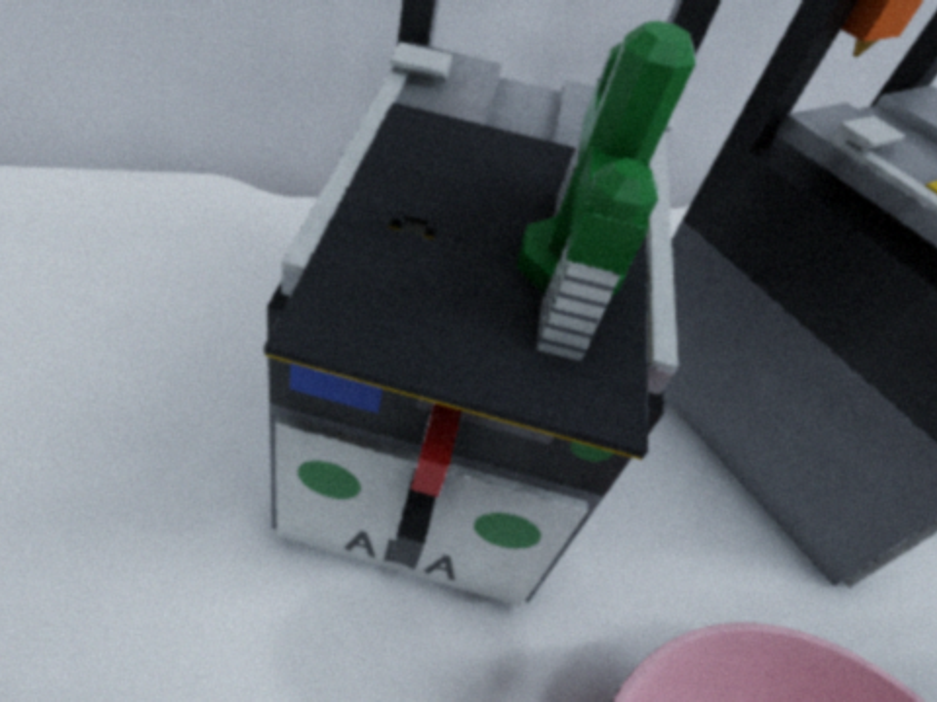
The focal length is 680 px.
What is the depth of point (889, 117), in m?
0.325
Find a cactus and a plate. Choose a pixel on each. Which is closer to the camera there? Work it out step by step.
Cactus: pixel (629, 96), depth ≈ 15.4 cm
Plate: pixel (397, 330), depth ≈ 17.6 cm
Depths: 15.4 < 17.6
Closer: cactus
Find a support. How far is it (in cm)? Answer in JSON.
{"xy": [570, 283], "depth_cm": 16.2}
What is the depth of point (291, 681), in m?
0.278
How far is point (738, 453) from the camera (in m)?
0.367
